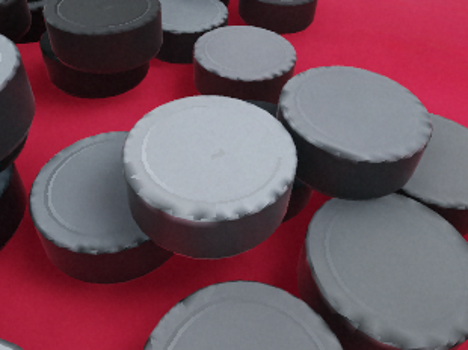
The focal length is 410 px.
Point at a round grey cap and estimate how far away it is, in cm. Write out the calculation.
Pixel: (224, 169)
Edges: (124, 177), (294, 177)
Size in pixels = 294 − 124 = 170 px
True size ≈ 3.1 cm
Distance = focal length × true size / size in pixels = 410 × 3.1 / 170 = 7.5 cm
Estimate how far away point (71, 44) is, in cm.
11.6
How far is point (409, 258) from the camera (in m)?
0.081
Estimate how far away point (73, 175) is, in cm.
9.1
